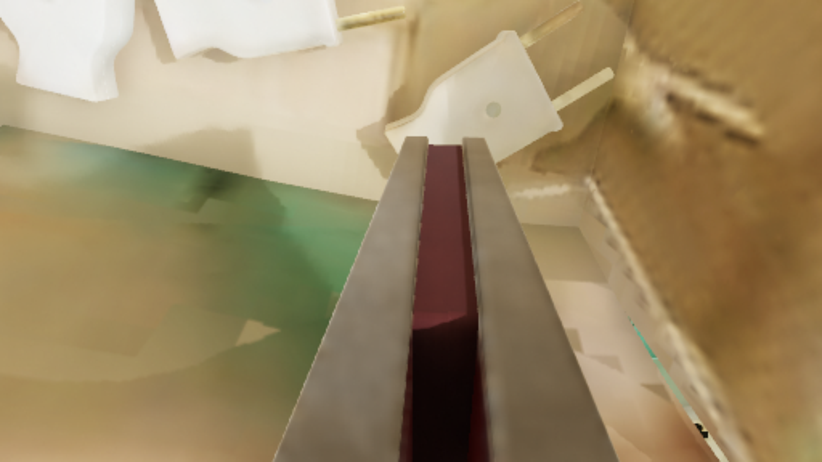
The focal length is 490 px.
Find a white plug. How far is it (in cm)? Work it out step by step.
Position in the image: (464, 103)
Edge pixels: (475, 53), (524, 146)
Size in the image = sqrt((524 - 475)^2 + (146 - 53)^2) = 105 px
Actual size: about 2.8 cm
Depth = focal length * actual size / size in the image = 490 * 2.8 / 105 = 13.1 cm
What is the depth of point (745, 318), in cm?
9.1
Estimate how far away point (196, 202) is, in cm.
13.6
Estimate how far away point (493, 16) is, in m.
0.134
